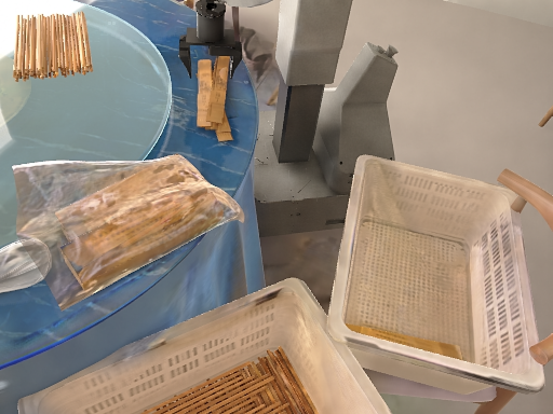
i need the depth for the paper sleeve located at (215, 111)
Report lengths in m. around 1.06 m
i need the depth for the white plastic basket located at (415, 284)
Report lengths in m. around 1.21 m
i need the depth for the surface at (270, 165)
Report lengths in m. around 1.71 m
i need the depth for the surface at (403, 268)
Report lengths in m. around 1.23 m
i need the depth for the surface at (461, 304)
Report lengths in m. around 1.18 m
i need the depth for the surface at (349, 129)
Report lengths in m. around 1.60 m
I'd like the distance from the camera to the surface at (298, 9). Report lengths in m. around 1.26 m
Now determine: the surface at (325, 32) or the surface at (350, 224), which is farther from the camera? the surface at (325, 32)
